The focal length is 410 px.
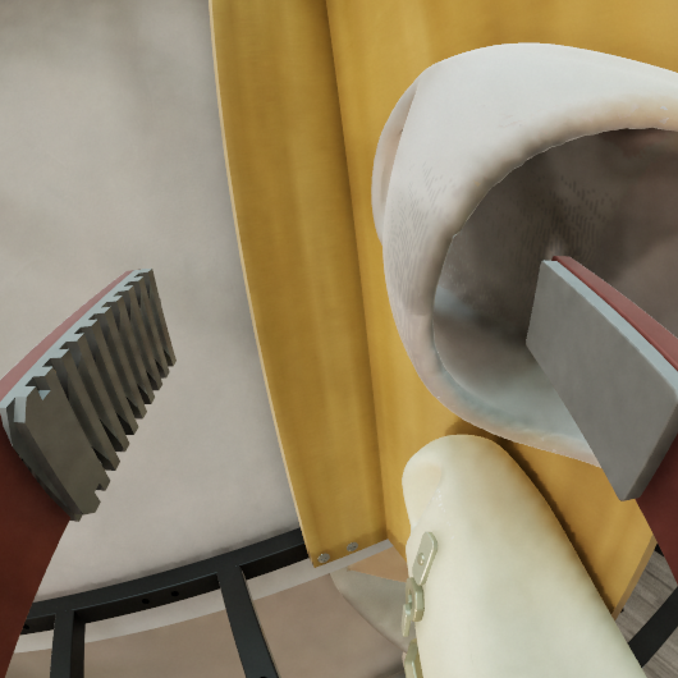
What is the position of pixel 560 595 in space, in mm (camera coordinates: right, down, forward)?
(91, 104, 127)

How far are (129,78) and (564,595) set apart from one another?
40.6cm

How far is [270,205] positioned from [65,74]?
7.87 inches

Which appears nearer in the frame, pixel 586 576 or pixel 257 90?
pixel 586 576

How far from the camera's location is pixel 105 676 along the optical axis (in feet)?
3.46

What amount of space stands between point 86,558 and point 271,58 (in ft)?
1.48

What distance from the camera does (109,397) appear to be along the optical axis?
55 millimetres

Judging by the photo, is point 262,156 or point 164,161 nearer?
point 262,156

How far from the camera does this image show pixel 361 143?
242 mm

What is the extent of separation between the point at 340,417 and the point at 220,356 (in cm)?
10.8

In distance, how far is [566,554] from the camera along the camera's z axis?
13.7cm

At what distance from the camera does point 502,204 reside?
13.0 cm

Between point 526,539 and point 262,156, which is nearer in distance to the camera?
point 526,539

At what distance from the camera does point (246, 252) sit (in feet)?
0.85

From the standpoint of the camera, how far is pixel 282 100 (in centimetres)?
23.9

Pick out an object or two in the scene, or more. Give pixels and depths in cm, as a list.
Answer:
- cream slipper (473, 618): 12.6 cm

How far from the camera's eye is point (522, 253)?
126mm

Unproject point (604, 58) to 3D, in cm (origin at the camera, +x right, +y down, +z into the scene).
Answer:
(6.2, -6.9, 6.7)
